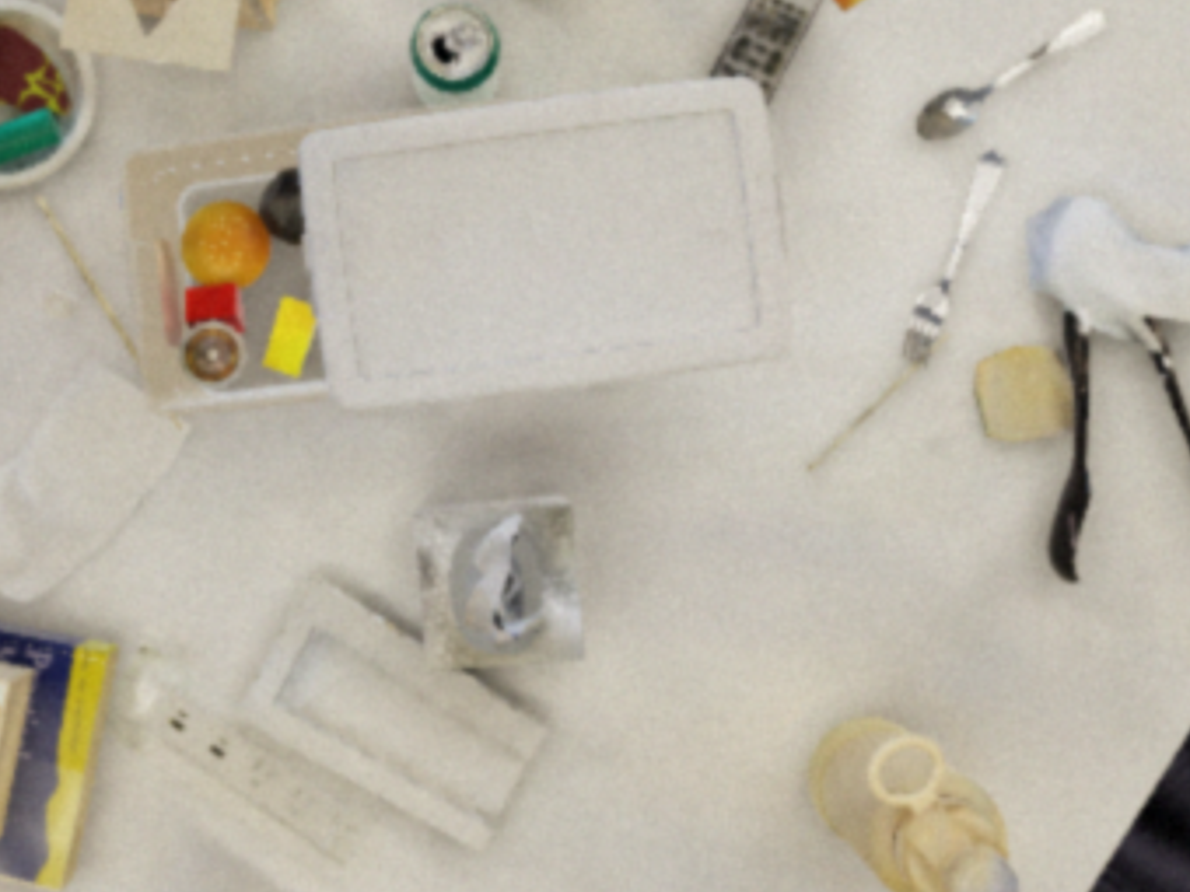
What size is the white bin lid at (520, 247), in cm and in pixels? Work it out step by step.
Real span ≈ 33.8 cm
Opposite edges: (308, 274), (783, 215)
Span in the image = √((783 - 308)² + (274 - 215)²) = 479 px
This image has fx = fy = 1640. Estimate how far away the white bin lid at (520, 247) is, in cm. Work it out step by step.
Depth = focal length × real span / span in the image = 1640 × 33.8 / 479 = 115.7 cm
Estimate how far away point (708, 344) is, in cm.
115.5
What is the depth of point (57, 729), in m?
1.25
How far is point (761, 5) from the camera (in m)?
1.25
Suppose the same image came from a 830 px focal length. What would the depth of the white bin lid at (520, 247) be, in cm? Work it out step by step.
Depth = focal length × real span / span in the image = 830 × 33.8 / 479 = 58.6 cm
